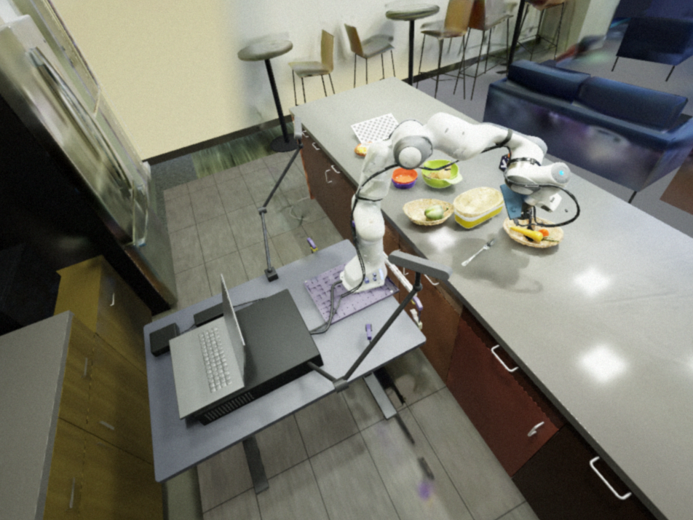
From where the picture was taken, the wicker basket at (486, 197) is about 5 feet away.
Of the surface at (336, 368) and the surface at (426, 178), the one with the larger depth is the surface at (426, 178).
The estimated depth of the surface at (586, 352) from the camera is 4 feet.
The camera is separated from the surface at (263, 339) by 4 feet.
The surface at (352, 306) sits 5 feet from the camera.
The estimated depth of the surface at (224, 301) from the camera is 4 feet.
